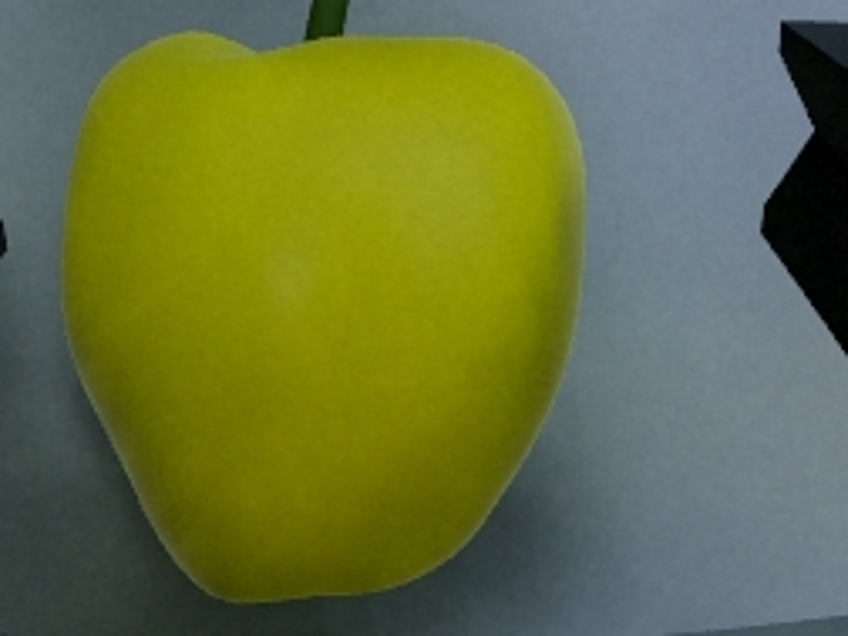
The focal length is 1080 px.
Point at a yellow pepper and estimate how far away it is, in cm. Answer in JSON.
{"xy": [371, 217], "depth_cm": 12.8}
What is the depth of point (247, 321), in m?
0.12
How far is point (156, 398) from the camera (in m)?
0.13
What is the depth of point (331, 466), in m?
0.13
